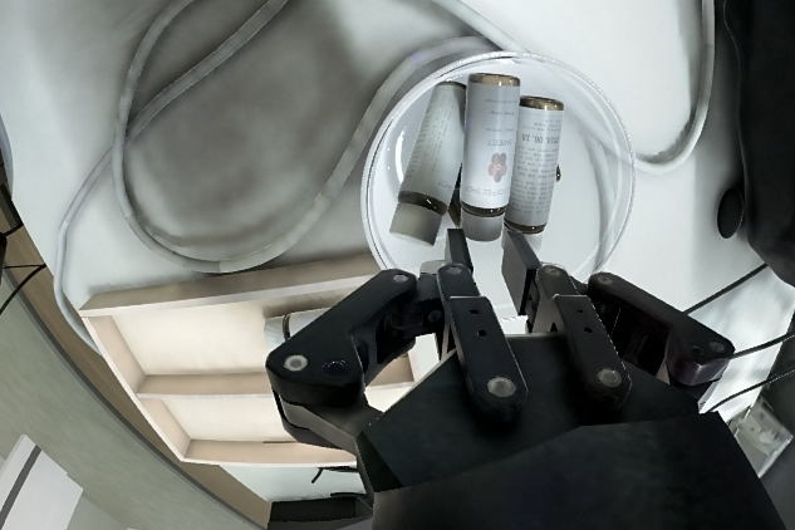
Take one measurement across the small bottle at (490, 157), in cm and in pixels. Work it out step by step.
Actual size ≈ 2.3 cm
Endpoints: (463, 155), (513, 159)
Apparent size = √((513 − 463)² + (159 − 155)²) = 50 px
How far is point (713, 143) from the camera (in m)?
0.21
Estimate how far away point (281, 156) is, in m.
0.20
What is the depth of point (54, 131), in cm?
17.6
